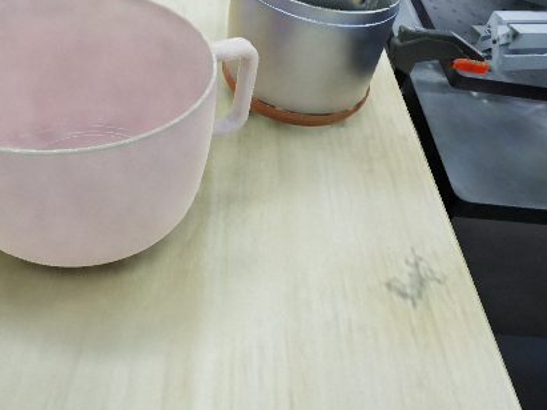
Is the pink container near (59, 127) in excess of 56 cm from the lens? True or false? false
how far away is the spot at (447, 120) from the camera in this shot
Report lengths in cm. 41.0
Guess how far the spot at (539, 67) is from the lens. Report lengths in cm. 47.0
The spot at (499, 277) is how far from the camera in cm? 125.9
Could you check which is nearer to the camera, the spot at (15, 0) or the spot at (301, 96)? spot at (15, 0)
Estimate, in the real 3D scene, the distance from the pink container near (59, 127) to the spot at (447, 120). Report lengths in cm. 32.2
